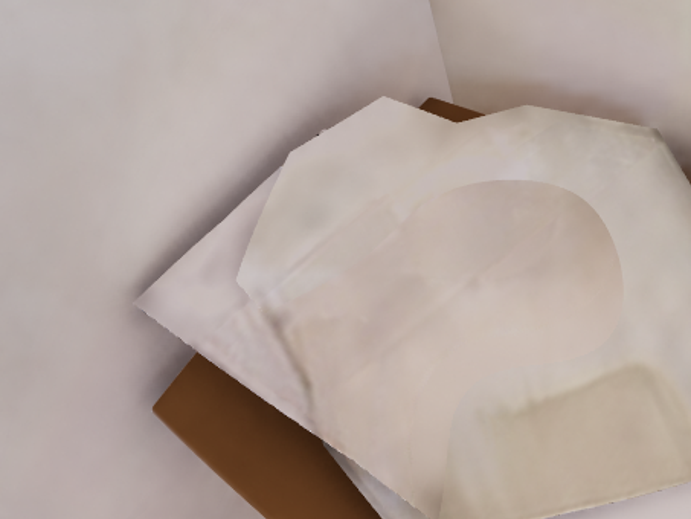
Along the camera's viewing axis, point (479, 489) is 188 mm out.
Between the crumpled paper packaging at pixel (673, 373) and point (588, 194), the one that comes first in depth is the crumpled paper packaging at pixel (673, 373).
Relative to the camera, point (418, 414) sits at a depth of 211 mm.
